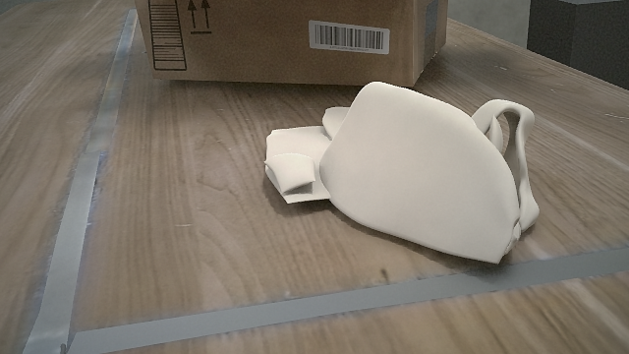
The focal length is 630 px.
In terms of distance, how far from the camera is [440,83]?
0.623 m

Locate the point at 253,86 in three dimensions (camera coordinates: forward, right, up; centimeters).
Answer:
(64.9, -6.3, 9.3)

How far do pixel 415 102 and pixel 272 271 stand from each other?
0.411ft

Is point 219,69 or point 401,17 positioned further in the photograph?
point 219,69

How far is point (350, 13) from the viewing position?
568 mm

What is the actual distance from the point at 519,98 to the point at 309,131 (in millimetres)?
201

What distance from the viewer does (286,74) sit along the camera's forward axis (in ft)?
2.014

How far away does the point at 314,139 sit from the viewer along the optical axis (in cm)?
47.6

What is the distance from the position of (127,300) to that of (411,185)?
15.6 cm

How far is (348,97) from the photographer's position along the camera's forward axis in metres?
0.594

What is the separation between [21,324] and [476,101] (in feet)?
1.353

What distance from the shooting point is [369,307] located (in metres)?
0.289

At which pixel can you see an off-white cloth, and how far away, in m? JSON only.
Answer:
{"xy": [434, 156], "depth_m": 0.333}

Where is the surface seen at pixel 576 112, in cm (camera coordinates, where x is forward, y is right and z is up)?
(52.2, 21.6, 5.3)

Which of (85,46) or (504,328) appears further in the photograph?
(85,46)

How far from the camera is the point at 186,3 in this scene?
617 millimetres

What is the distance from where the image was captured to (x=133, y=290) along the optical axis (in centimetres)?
31.2

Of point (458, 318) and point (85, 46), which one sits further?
point (85, 46)
